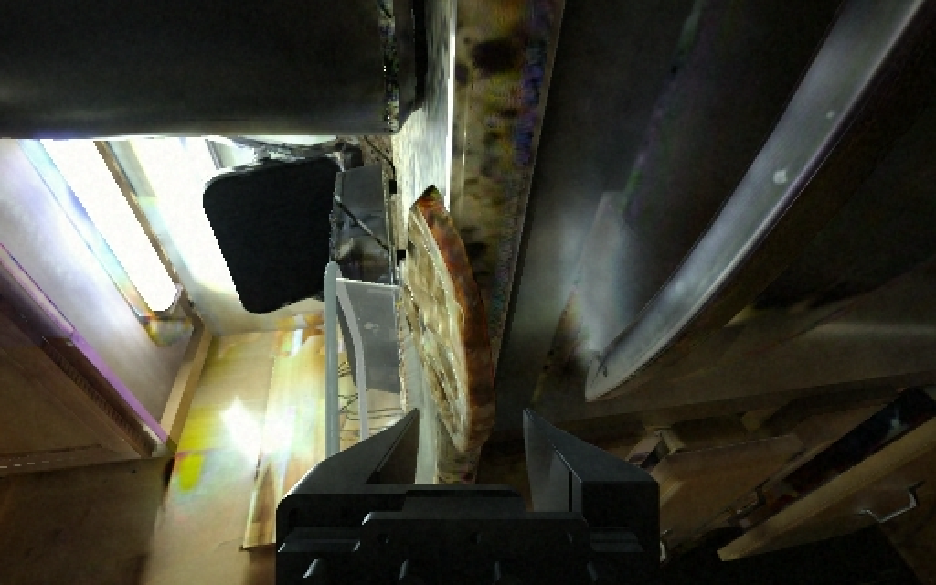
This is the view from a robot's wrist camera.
| the surface at (602, 386) in-plane end effector correction (millimetres) | 81 right, then 1 up |
| the surface at (728, 474) in-plane end effector correction (millimetres) | 234 right, then 103 down |
| the surface at (739, 319) in-plane end effector correction (millimetres) | 172 right, then 42 up |
| the surface at (602, 386) approach depth from the gripper tips (millimetres) | 73 |
| TCP to the surface at (728, 474) along tool axis (millimetres) | 198 |
